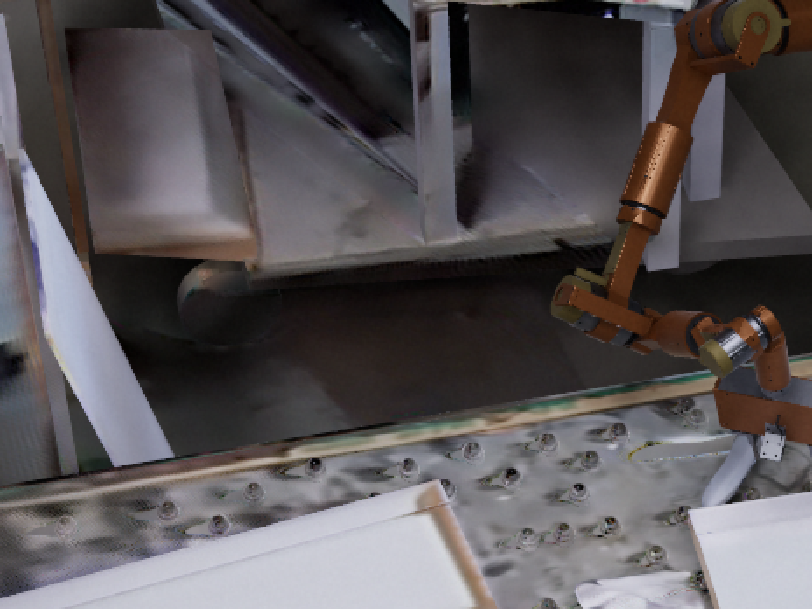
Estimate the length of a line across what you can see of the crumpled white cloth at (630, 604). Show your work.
Actual span ≈ 15.9 cm
Endpoints: (583, 607), (704, 600)
Apparent span = √((704 - 583)² + (607 - 600)²) = 121 px
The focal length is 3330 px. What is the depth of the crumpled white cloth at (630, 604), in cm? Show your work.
Distance = focal length · actual span / apparent span = 3330 · 15.9 / 121 = 437.6 cm
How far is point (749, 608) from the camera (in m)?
4.220
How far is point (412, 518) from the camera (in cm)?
433.1
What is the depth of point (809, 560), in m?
4.273
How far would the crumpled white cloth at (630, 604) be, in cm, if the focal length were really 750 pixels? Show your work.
Distance = focal length · actual span / apparent span = 750 · 15.9 / 121 = 98.6 cm
